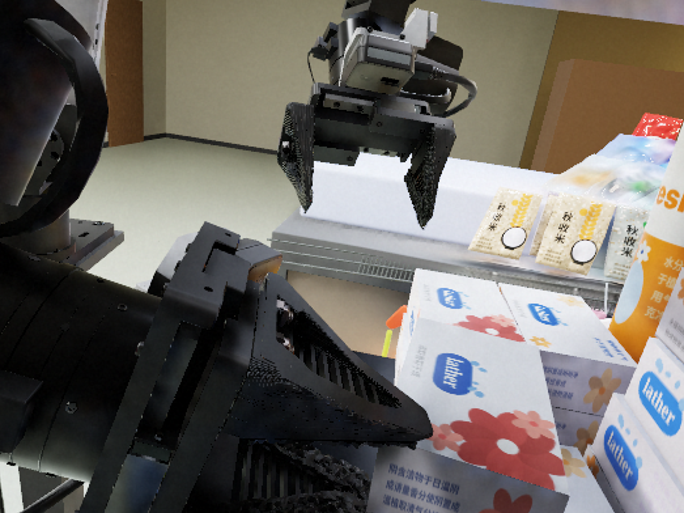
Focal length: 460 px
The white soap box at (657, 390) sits 202mm from the camera.
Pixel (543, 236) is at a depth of 1579mm.
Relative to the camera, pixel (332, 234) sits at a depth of 1710mm.
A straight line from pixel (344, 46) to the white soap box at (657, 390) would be 355mm long.
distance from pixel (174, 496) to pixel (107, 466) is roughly 19mm
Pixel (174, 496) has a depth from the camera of 124mm.
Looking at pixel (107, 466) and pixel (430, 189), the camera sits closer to pixel (107, 466).
